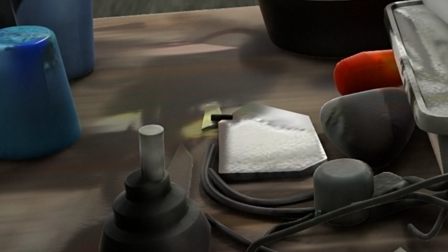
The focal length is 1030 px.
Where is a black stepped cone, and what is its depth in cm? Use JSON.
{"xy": [156, 242], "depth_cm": 58.0}
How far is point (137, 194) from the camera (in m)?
0.58
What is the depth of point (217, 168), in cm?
73.8
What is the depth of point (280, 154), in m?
0.74
